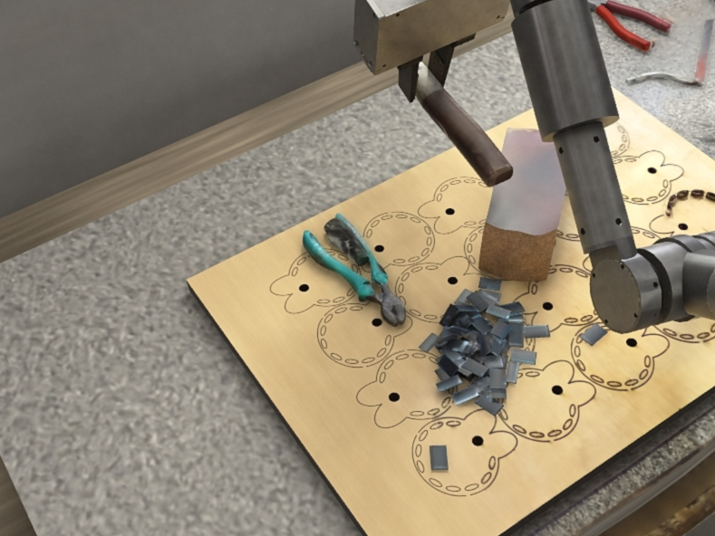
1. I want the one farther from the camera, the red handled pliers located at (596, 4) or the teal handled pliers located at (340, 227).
red handled pliers
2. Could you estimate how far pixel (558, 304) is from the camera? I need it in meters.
0.946
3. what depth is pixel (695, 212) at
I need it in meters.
1.021
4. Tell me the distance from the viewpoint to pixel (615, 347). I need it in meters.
0.908
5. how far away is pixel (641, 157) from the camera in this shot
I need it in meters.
1.083
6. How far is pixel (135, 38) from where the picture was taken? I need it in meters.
1.230
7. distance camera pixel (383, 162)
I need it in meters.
1.124
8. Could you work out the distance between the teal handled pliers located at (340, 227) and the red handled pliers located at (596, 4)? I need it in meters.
0.556
